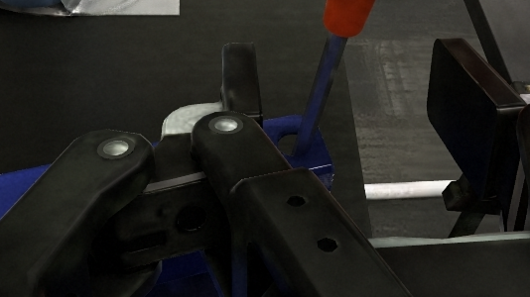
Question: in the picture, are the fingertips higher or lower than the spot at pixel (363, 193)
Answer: higher

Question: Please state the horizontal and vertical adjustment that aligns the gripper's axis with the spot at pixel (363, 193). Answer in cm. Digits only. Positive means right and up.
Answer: [3.6, -11.1]

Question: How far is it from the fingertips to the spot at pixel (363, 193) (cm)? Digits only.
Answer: 15.5

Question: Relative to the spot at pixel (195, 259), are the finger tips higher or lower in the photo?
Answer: higher

